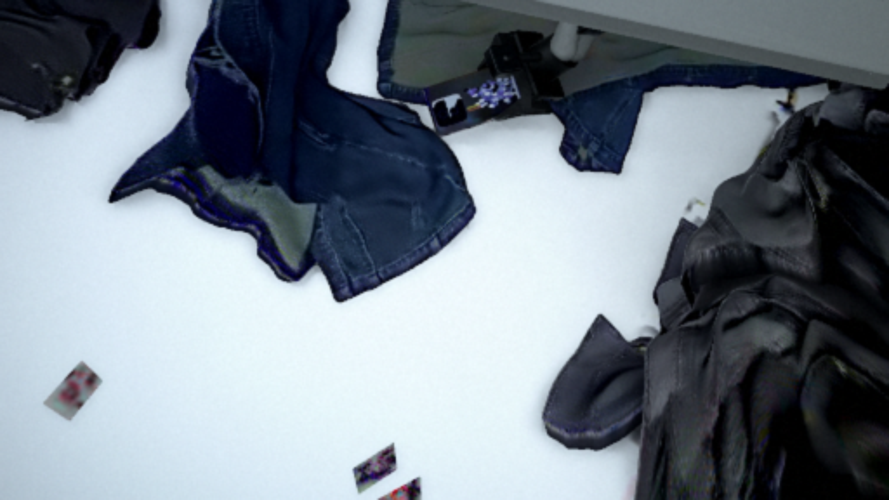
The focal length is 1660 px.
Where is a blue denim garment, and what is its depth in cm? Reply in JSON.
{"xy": [278, 160], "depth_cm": 242.0}
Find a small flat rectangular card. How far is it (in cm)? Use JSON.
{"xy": [84, 379], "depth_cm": 240.4}
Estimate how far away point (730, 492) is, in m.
2.195
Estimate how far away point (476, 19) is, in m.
2.479
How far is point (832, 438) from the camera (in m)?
2.097
